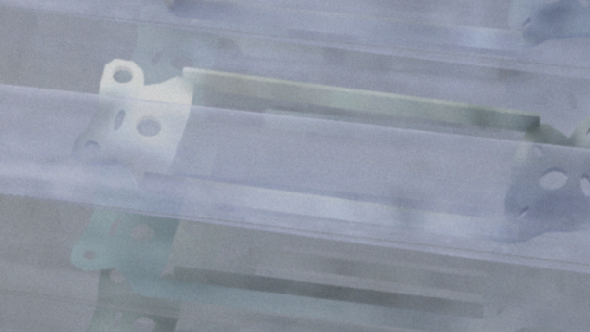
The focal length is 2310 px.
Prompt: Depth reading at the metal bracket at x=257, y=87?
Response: approximately 45.4 cm

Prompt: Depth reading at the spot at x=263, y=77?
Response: approximately 45.3 cm

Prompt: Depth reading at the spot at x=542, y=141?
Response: approximately 44.2 cm

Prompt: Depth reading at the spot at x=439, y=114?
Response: approximately 44.8 cm

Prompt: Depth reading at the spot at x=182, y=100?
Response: approximately 45.4 cm

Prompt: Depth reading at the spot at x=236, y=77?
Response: approximately 45.4 cm

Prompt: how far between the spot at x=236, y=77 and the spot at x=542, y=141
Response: approximately 6.1 cm

